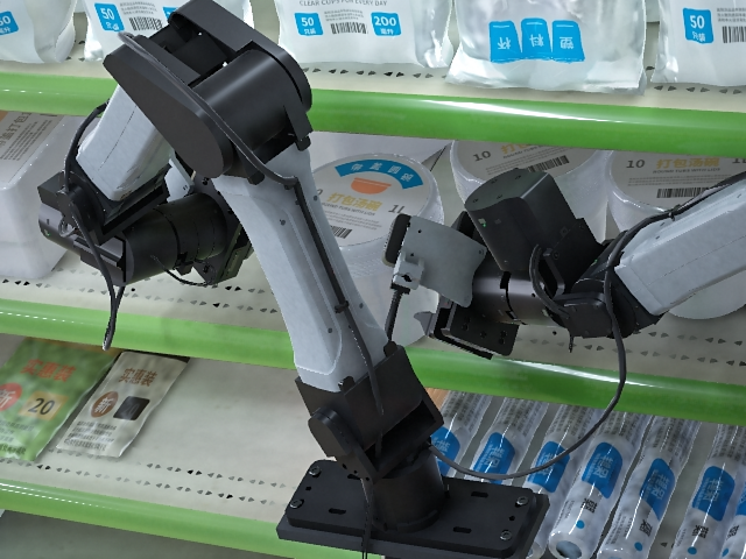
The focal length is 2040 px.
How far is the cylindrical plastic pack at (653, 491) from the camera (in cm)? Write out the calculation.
Real size ≈ 4.3 cm
Edge pixels: (628, 481), (670, 498)
Size in pixels = √((670 - 628)² + (498 - 481)²) = 45 px
Distance from the camera = focal length · real size / size in pixels = 2040 · 4.3 / 45 = 194.9 cm
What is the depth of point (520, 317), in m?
1.615
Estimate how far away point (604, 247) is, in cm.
158.5
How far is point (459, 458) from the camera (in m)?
2.061
